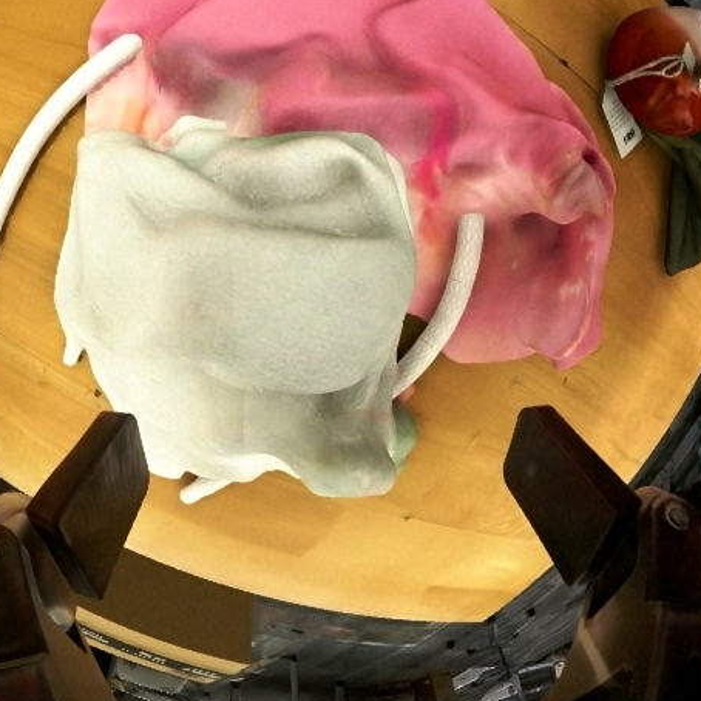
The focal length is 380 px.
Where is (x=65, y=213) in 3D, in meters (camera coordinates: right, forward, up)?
(-0.149, 0.151, 0.068)

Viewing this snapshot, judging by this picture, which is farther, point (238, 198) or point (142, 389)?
point (142, 389)

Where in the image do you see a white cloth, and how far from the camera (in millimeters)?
(178, 244), 104 millimeters

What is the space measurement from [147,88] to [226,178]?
8.3cm

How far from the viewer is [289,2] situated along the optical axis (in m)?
0.086

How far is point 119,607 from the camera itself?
46.3 centimetres

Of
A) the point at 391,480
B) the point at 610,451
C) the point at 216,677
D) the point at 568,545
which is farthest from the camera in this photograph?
the point at 216,677

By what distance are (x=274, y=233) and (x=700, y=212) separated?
0.961 feet

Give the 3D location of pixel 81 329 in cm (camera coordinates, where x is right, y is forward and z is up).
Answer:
(-11.8, 14.0, 0.6)

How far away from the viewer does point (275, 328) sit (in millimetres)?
109

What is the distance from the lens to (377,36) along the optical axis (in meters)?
0.094

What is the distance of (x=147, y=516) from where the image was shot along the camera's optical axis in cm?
23.8

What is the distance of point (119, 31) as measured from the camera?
0.108 meters

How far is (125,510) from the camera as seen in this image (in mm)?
63

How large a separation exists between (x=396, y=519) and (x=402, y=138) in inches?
9.54

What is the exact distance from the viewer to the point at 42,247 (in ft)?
0.510

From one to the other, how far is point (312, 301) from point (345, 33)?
0.090 metres

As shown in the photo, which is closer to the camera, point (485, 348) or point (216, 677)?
point (485, 348)
